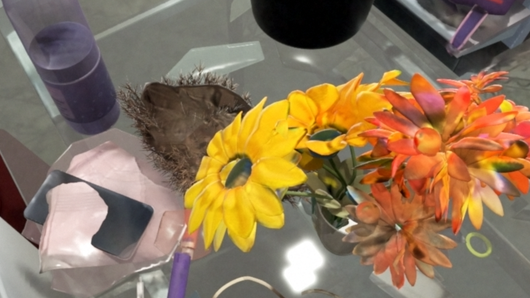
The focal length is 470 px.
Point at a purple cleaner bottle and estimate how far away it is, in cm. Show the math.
Pixel: (42, 35)
Edges: (32, 63), (93, 36)
Span in pixels = sqrt((93 - 32)^2 + (63 - 36)^2) = 67 px
Actual span: about 7.4 cm
Depth = focal length * actual span / span in pixels = 470 * 7.4 / 67 = 51.9 cm
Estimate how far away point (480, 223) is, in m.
0.270
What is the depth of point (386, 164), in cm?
34.5
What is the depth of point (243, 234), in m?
0.352
